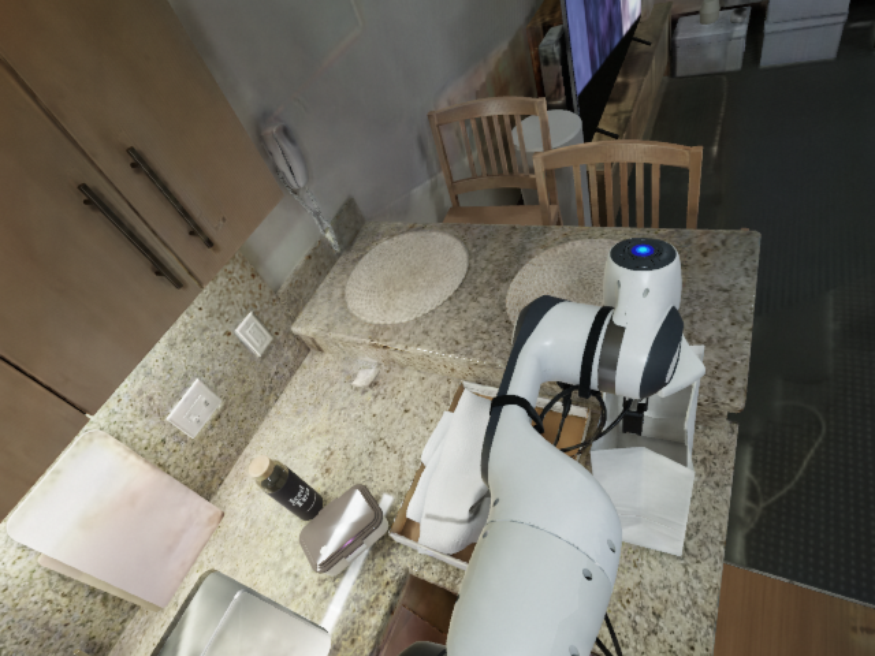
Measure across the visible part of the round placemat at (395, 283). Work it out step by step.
Physical size ≈ 39.4 cm
Edges: (350, 312), (462, 242)
Size in pixels = √((462 - 350)² + (312 - 242)²) = 132 px
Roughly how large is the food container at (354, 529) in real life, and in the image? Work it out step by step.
Physical size ≈ 18.6 cm
Edges: (307, 560), (376, 501)
Size in pixels = √((376 - 307)² + (560 - 501)²) = 91 px
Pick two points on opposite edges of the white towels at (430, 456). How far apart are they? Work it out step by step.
Physical size ≈ 25.4 cm
Edges: (411, 519), (445, 411)
Size in pixels = √((445 - 411)² + (519 - 411)²) = 113 px
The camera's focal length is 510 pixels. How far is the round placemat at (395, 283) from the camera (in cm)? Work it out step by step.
Distance = focal length · physical size / size in pixels = 510 · 39.4 / 132 = 152.2 cm
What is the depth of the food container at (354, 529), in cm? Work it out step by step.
Distance = focal length · physical size / size in pixels = 510 · 18.6 / 91 = 104.2 cm
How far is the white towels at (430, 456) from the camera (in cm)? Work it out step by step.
Distance = focal length · physical size / size in pixels = 510 · 25.4 / 113 = 114.6 cm
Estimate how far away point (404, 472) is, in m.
1.227
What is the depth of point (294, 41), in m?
1.432
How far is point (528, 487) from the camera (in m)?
0.419
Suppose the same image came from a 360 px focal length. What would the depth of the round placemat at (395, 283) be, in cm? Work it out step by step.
Distance = focal length · physical size / size in pixels = 360 · 39.4 / 132 = 107.5 cm
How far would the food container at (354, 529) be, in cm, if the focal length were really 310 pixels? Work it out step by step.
Distance = focal length · physical size / size in pixels = 310 · 18.6 / 91 = 63.4 cm
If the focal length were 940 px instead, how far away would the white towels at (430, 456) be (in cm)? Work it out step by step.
Distance = focal length · physical size / size in pixels = 940 · 25.4 / 113 = 211.3 cm
